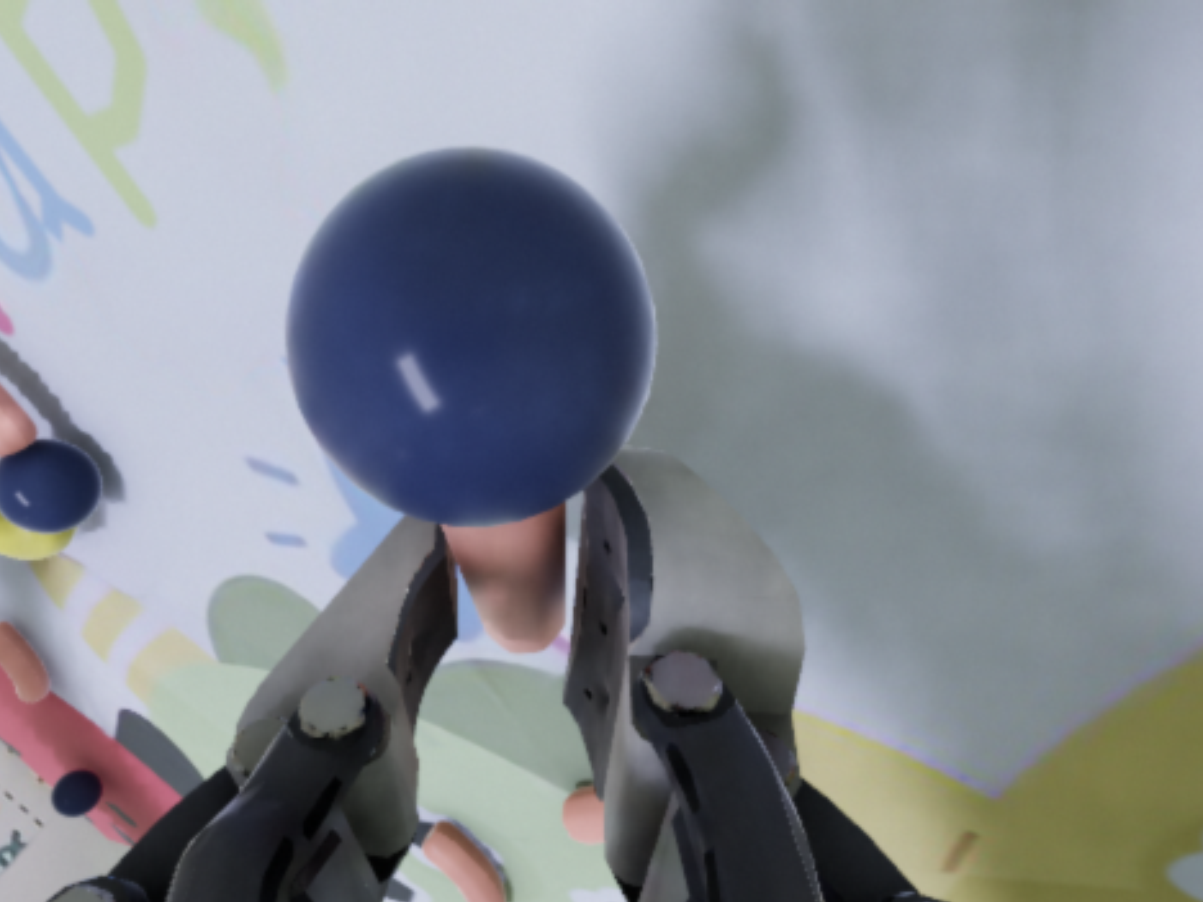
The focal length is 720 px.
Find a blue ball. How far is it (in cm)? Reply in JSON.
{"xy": [469, 345], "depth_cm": 5.4}
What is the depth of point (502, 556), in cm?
10.0
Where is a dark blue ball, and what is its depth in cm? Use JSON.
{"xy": [34, 494], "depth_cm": 25.1}
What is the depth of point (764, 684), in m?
0.08
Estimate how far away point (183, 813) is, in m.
0.09
